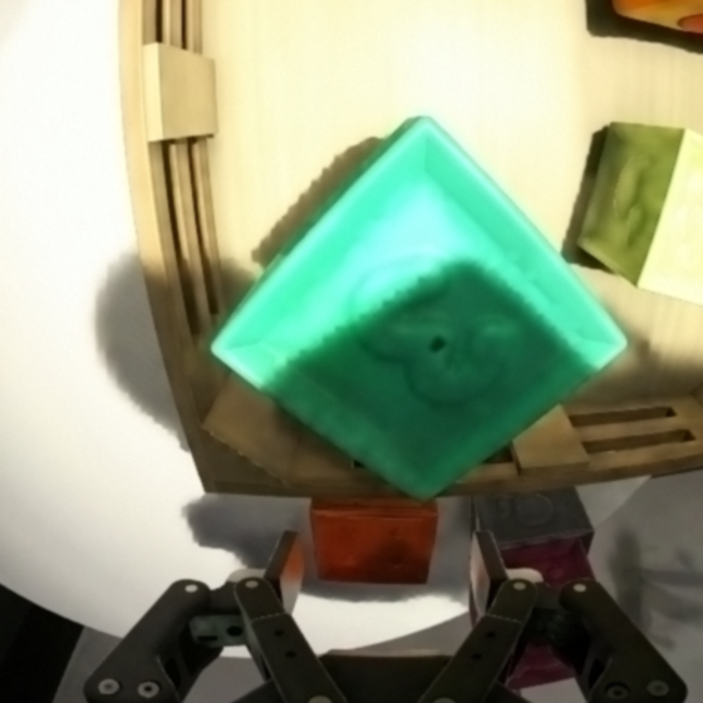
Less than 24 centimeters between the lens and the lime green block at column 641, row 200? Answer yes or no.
yes
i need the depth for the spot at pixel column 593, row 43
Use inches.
I'd estimate 5.0 inches.
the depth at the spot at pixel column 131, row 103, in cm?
11.0 centimeters from the camera.
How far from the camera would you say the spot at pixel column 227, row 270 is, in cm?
I'd estimate 18.5 centimeters.
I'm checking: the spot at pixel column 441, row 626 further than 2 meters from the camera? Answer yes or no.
no
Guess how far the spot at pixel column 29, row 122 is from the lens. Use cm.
Roughly 16.1 centimeters from the viewpoint.
